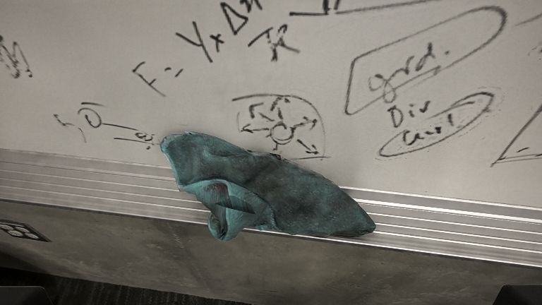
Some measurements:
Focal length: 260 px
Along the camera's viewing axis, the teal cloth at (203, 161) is 28.4 centimetres out.
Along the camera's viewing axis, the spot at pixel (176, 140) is 29.9 centimetres out.
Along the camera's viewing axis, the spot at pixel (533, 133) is 24.5 centimetres out.
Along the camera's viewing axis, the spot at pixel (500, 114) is 23.4 centimetres out.
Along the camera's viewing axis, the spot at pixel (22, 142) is 36.3 centimetres out.
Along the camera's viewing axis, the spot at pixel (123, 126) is 31.1 centimetres out.
